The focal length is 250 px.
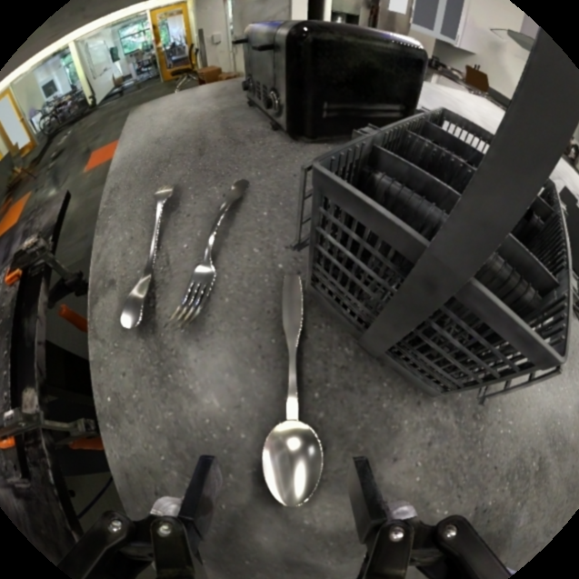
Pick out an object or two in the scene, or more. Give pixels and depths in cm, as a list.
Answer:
- silver spoon (289, 449): 14.3 cm
- dark grey cutlery basket (471, 278): 7.1 cm
- utensil (203, 273): 20.9 cm

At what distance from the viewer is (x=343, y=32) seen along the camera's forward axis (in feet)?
0.61

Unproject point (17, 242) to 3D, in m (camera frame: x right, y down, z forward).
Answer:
(-0.473, -0.082, 0.242)

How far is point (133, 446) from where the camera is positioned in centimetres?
13.7

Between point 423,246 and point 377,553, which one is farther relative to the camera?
point 423,246

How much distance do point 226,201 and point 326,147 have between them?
0.18 metres

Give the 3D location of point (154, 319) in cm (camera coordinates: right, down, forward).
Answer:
(-11.5, 2.5, 19.0)

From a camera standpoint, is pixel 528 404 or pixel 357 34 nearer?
pixel 528 404

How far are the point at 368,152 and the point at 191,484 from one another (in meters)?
0.19

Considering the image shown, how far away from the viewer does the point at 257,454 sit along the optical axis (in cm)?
14.2

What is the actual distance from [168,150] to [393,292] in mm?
398

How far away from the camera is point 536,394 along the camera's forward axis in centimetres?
14.6

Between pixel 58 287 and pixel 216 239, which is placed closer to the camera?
pixel 216 239

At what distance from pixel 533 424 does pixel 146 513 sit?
34.5 cm

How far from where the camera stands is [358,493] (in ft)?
0.24

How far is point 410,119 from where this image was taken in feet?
0.46

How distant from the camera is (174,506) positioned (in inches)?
2.41

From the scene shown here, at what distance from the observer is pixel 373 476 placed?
3.04 inches
